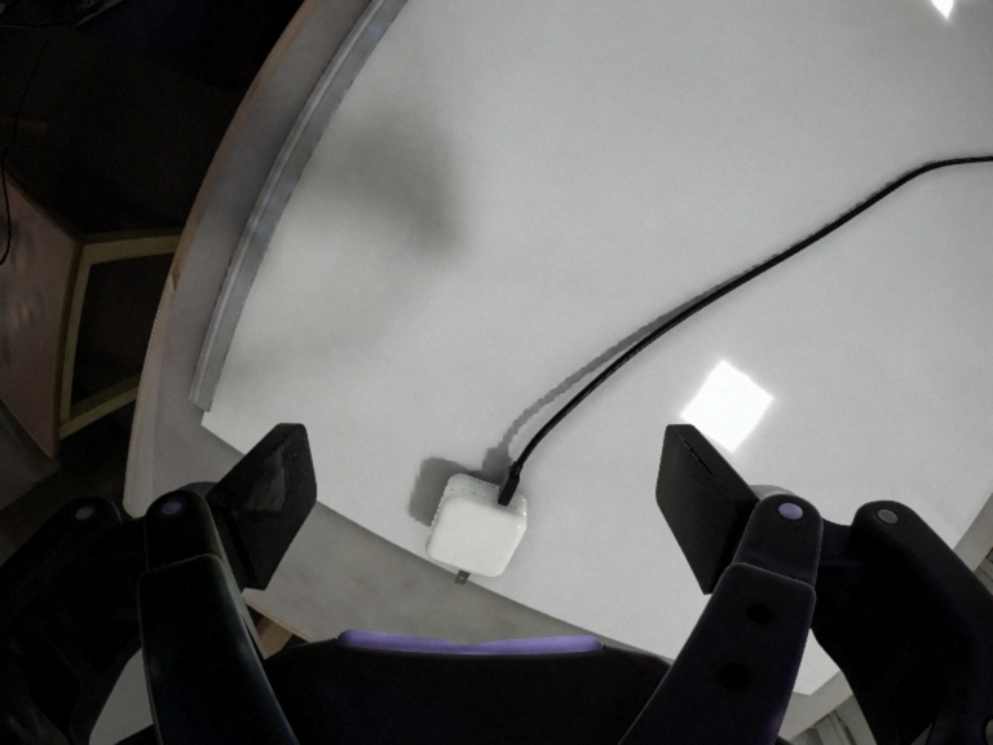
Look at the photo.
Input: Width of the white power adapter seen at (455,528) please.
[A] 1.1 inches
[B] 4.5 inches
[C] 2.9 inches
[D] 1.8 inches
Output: D
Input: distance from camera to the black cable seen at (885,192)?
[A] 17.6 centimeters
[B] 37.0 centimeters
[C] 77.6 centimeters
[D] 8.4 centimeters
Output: A
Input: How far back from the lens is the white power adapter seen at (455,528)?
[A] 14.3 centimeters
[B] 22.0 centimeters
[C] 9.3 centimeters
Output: B
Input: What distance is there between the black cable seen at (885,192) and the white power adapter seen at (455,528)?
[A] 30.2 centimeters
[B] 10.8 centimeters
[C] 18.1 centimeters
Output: A
